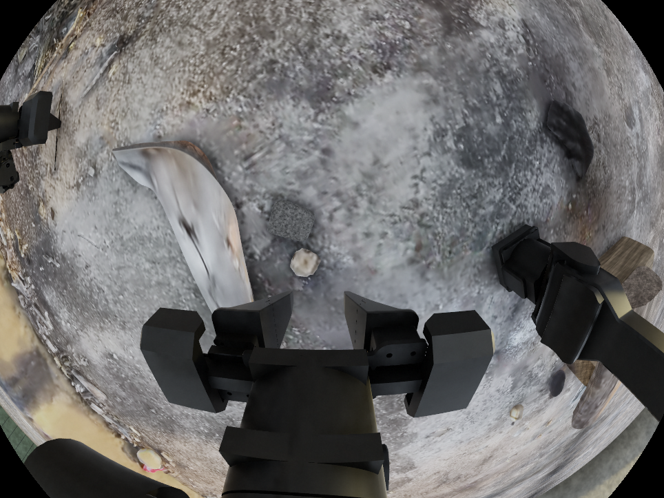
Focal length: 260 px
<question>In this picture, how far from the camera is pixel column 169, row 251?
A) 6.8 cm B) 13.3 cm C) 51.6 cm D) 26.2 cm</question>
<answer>D</answer>
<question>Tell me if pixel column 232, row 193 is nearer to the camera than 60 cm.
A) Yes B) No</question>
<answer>A</answer>
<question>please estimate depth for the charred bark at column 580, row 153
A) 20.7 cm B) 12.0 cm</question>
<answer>A</answer>
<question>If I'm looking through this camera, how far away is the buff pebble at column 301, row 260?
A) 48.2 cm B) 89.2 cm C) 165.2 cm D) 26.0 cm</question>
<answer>D</answer>
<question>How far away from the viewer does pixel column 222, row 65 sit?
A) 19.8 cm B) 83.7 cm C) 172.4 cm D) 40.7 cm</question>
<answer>A</answer>
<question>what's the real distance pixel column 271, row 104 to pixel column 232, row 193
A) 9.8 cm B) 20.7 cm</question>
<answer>A</answer>
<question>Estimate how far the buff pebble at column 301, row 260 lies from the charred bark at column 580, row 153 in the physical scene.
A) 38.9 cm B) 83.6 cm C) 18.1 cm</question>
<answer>A</answer>
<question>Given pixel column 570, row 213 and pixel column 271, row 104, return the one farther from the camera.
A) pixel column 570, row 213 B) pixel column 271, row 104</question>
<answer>A</answer>
